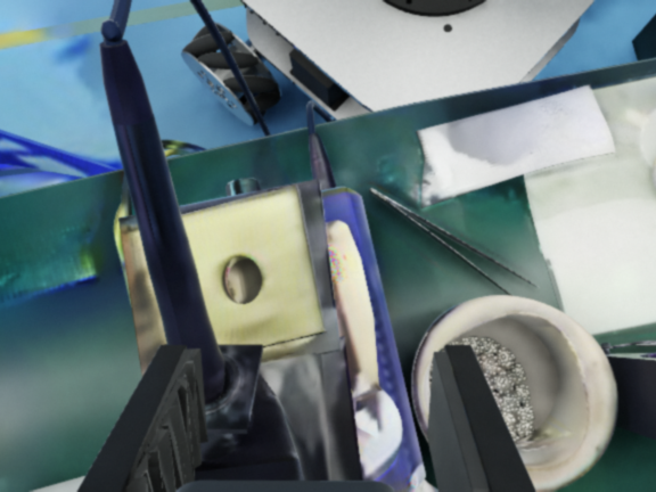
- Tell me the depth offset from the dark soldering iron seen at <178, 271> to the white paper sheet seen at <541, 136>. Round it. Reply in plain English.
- 20 cm.
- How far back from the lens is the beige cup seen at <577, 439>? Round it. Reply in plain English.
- 30 cm, roughly.
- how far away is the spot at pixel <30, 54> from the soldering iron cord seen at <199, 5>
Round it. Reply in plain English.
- Around 115 cm, point to point.
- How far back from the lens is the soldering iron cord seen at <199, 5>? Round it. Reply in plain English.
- About 25 cm.
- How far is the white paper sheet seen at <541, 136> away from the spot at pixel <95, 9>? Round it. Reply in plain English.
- It's about 113 cm.
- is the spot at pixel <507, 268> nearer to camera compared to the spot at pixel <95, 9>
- Yes
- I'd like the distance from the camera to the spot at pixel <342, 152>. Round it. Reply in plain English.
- That's 38 cm.
